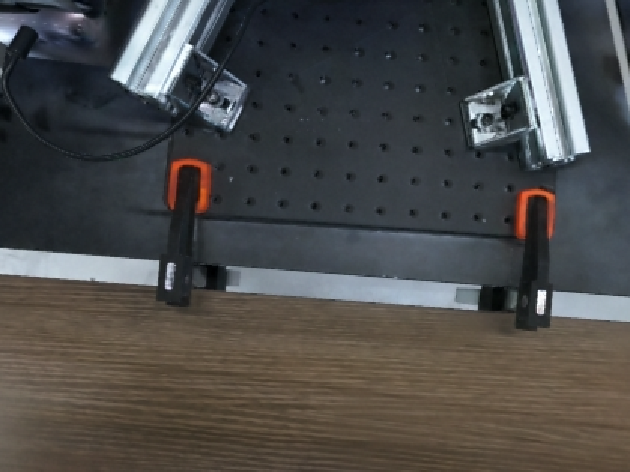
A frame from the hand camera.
Query: How far from the camera would you say the surface at (414,142) is? I need it in centimetres.
Result: Approximately 38.3 cm
Query: From this vantage point, how far off is the surface at (396,118)? I need it in centimetres.
Result: Approximately 38.6 cm
Query: From the camera, how far is the surface at (435,254)? I need it in centimetres.
Result: Approximately 38.7 cm
Query: How far away does the surface at (594,274) sit from the point where this was shot? I need it in centimetres.
Result: Approximately 37.9 cm
Query: Please tell me the depth of the surface at (319,349) as seen from the camera. I need it in centimetres.
Result: Approximately 39.0 cm
Query: what is distance of the surface at (620,72) to the camera
I need it in centimetres.
Result: Approximately 39.3 cm
Query: Tell me how far it is between the surface at (435,254) and the surface at (487,187). I need it in centimetres.
Result: Approximately 6.8 cm
Query: For this image, determine the depth of the surface at (487,187). I need it in centimetres.
Result: Approximately 37.7 cm
